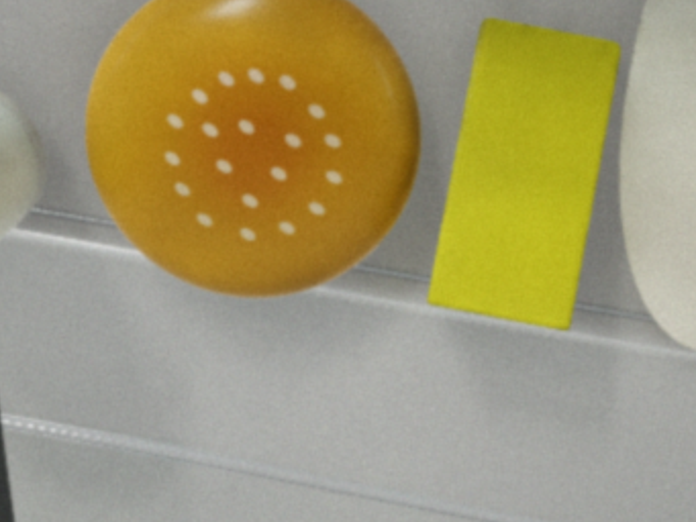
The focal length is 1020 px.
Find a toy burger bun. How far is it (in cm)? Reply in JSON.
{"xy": [258, 94], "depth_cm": 20.2}
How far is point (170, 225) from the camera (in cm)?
21.4
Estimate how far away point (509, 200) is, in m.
0.206
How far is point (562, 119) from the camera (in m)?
0.207
